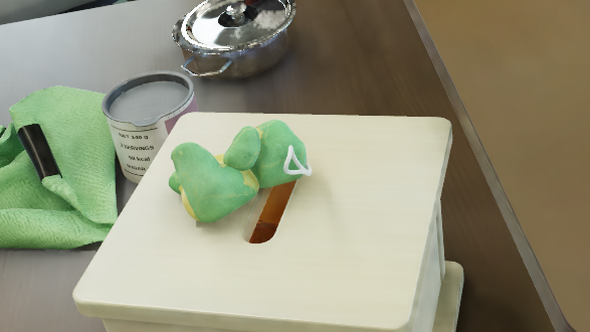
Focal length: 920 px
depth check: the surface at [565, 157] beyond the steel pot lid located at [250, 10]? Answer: no
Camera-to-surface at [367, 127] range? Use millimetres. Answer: 475 millimeters
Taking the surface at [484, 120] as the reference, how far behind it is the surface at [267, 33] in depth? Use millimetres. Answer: 302 millimeters
